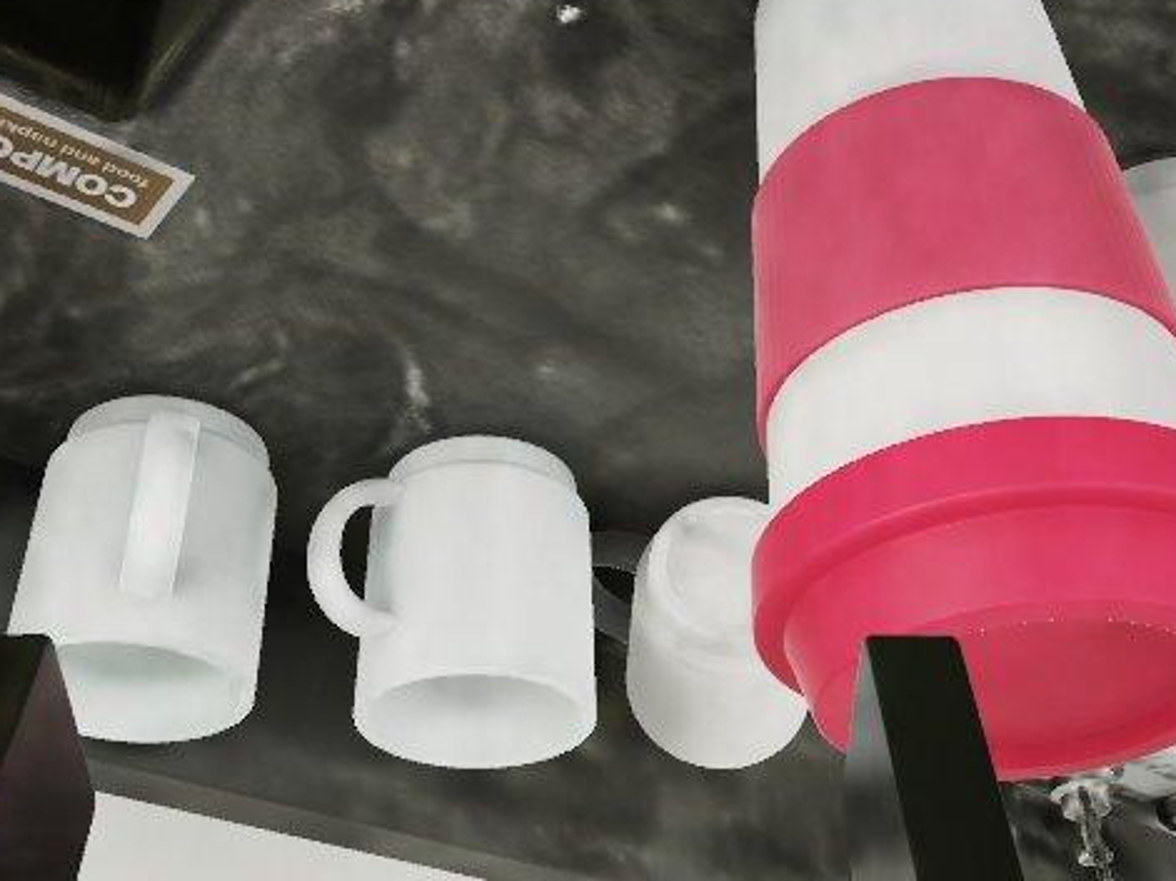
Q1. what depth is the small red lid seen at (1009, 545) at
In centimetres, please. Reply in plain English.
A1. The camera is separated from the small red lid seen at (1009, 545) by 25.1 cm.

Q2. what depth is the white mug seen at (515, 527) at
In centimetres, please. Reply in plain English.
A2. The camera is separated from the white mug seen at (515, 527) by 51.0 cm.

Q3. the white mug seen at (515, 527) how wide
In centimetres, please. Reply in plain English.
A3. The span of the white mug seen at (515, 527) from edge to edge is 8.9 cm.

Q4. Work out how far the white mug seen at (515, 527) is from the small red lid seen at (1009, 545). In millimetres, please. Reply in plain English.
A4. The small red lid seen at (1009, 545) lies at a distance from the white mug seen at (515, 527) of about 277 mm.

